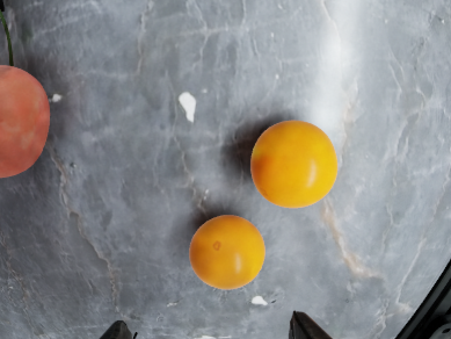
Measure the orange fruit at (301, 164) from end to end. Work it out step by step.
Physical size ≈ 3.1 cm
Edges: (250, 164), (337, 164)
Size in pixels = 337 − 250 = 87 px
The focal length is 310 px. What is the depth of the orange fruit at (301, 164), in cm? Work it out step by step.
Distance from the camera = focal length × physical size ÷ size in pixels = 310 × 3.1 ÷ 87 = 11.0 cm
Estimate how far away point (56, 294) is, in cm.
16.7
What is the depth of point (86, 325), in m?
0.182
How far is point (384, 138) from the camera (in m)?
0.128
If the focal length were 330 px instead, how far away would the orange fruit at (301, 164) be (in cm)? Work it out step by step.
Distance from the camera = focal length × physical size ÷ size in pixels = 330 × 3.1 ÷ 87 = 11.8 cm
